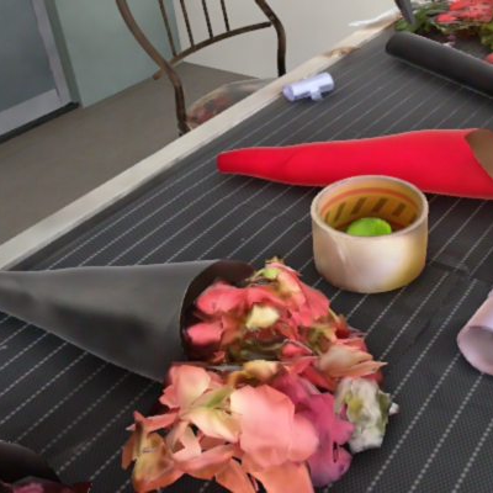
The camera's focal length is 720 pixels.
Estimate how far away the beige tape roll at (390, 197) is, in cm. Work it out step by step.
Physical size: about 8.2 cm
Opposite edges: (313, 234), (427, 234)
Size in pixels = 427 - 313 = 114 px
Depth = focal length * physical size / size in pixels = 720 * 8.2 / 114 = 51.8 cm
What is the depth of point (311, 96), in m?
0.801
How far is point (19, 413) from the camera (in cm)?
44.5
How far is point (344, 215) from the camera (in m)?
0.573
